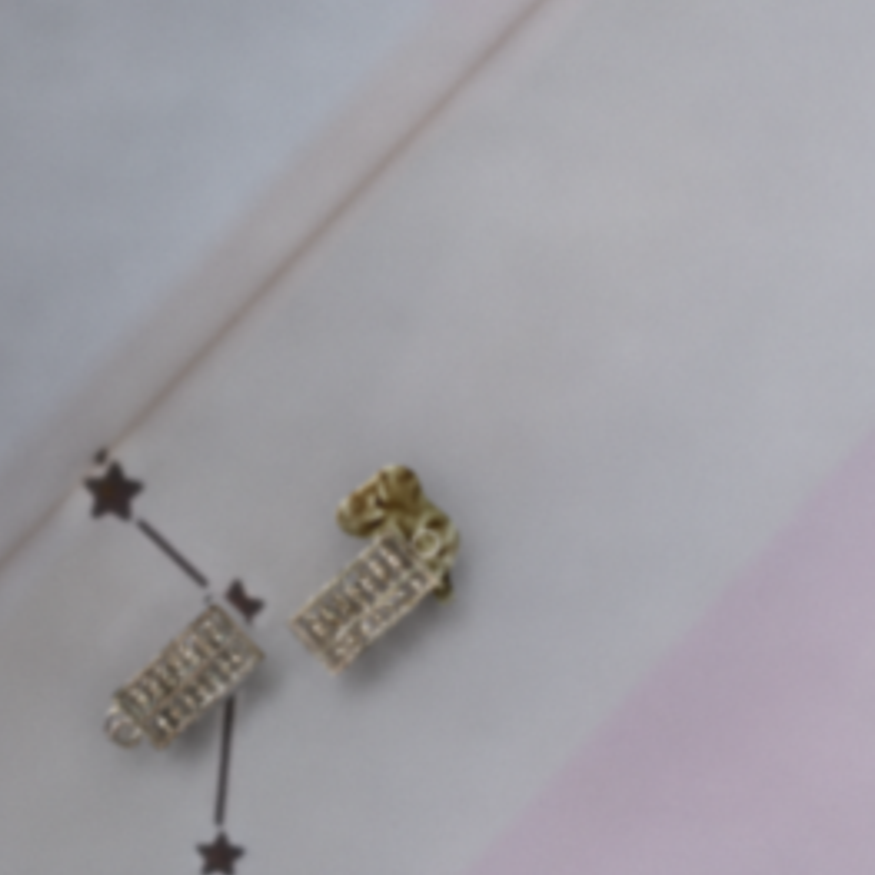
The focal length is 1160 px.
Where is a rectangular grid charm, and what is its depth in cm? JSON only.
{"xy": [164, 653], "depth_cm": 12.3}
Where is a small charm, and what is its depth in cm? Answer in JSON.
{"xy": [390, 494], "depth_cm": 12.2}
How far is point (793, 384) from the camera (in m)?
0.122
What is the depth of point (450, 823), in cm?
12.7
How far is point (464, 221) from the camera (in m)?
0.122
